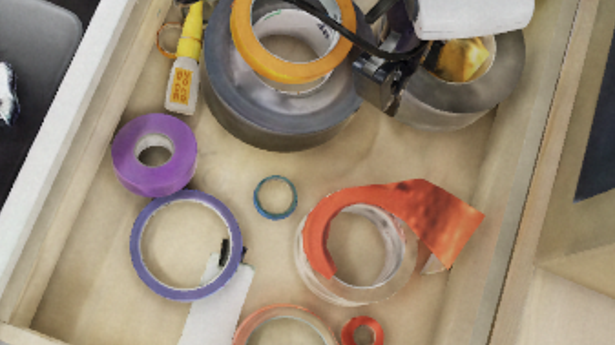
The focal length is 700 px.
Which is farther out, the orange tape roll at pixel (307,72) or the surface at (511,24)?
the orange tape roll at pixel (307,72)
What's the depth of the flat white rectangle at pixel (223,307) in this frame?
57.7 centimeters
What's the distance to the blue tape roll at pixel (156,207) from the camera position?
57.4 centimeters
